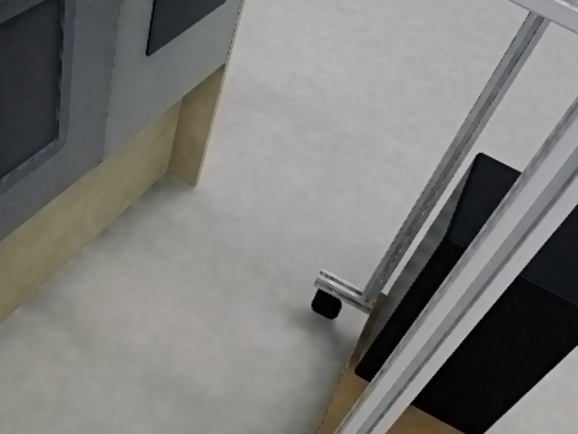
**Question:** Which of the point at column 136, row 126 and the point at column 28, row 78 is the camera farther from?
**Answer:** The point at column 136, row 126.

**Question:** Which of the point at column 381, row 33 and the point at column 180, row 390 is the camera farther from?
**Answer:** The point at column 381, row 33.

**Question:** Which of the point at column 108, row 242 and the point at column 425, row 58 is the camera farther from?
**Answer:** The point at column 425, row 58.

**Question:** So how far away from us is the point at column 529, row 202 in this picture?
**Answer:** 0.280 metres.

**Question:** what is distance between the point at column 529, row 202 and the point at column 108, row 242
**Answer:** 0.822 metres.

